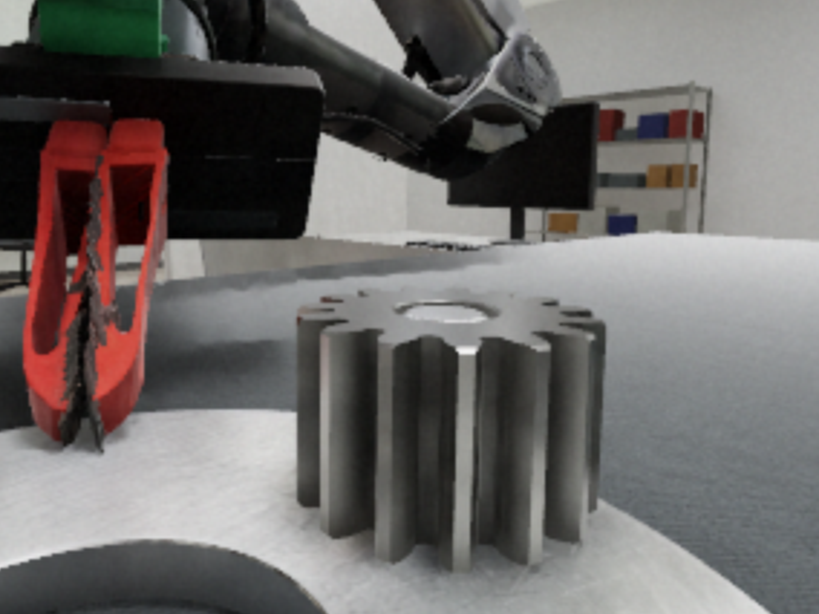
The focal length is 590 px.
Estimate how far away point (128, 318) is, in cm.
23.0
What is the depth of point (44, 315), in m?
0.112
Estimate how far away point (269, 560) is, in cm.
6.8
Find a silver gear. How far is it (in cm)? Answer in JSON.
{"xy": [448, 482], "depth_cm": 6.6}
